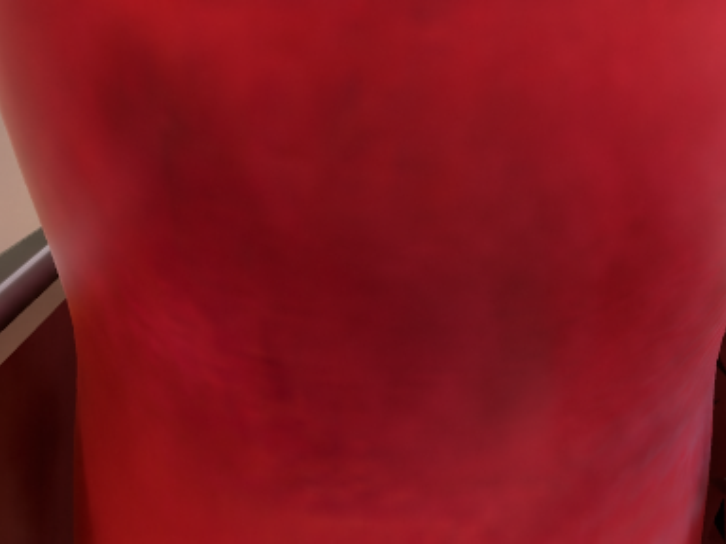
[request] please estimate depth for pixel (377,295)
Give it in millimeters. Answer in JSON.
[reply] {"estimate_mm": 38}
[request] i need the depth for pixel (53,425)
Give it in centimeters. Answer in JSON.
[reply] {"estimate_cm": 7}
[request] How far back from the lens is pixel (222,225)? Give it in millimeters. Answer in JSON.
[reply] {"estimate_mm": 36}
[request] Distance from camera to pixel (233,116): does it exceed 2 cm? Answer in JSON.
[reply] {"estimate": true}
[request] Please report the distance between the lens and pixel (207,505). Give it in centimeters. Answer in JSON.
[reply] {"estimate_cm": 5}
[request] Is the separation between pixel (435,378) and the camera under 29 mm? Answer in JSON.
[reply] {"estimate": false}
